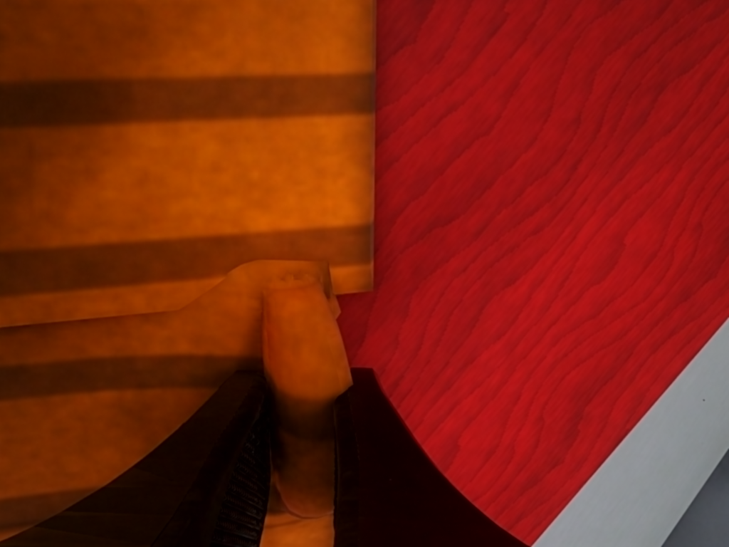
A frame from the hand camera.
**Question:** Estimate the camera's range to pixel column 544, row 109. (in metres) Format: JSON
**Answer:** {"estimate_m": 0.158}

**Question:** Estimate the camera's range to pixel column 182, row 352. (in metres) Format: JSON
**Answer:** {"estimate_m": 0.127}

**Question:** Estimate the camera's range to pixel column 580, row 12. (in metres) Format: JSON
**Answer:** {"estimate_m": 0.154}

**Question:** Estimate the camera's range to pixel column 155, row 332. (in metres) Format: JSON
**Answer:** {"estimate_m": 0.126}

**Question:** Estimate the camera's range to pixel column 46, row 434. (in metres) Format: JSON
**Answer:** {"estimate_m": 0.130}

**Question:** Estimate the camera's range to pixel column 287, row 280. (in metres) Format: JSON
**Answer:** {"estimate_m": 0.123}

